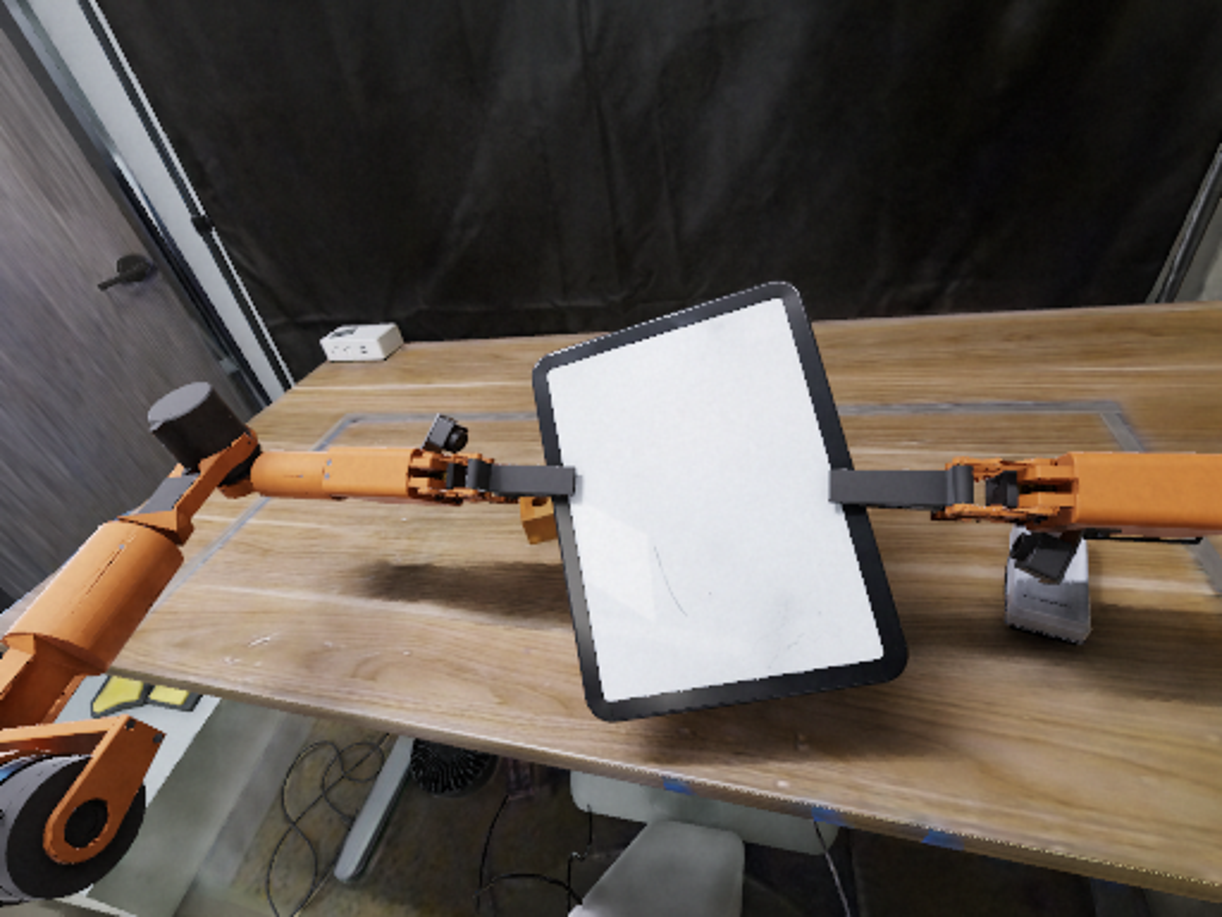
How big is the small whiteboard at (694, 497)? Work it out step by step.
Real size: about 28.0 cm
Opposite edges: (642, 322), (755, 702)
Size in the image = sqrt((755 - 642)^2 + (702 - 322)^2) = 396 px
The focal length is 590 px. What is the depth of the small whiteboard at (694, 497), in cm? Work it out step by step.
Depth = focal length * real size / size in the image = 590 * 28.0 / 396 = 41.7 cm
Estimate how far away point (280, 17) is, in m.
0.885
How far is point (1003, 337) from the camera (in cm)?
80.5
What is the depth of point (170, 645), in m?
0.629
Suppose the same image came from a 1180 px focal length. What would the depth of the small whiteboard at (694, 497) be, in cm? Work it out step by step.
Depth = focal length * real size / size in the image = 1180 * 28.0 / 396 = 83.4 cm
